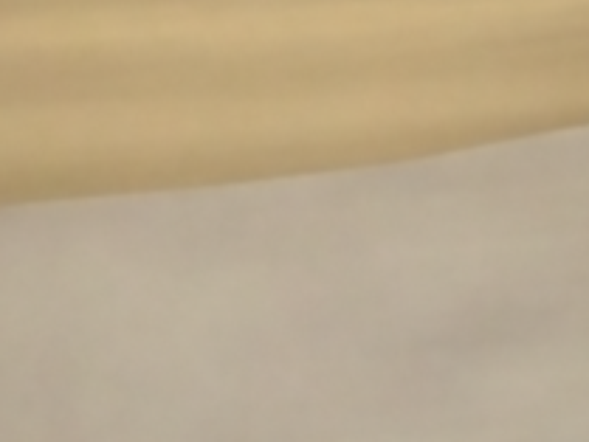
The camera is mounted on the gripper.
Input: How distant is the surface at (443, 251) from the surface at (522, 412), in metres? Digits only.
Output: 0.02
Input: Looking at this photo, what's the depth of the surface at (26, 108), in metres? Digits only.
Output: 0.22
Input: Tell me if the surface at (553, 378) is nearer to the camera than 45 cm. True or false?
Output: True
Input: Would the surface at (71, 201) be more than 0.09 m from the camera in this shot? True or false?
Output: True
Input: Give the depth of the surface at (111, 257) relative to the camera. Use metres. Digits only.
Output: 0.20
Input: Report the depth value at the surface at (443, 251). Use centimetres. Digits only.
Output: 20
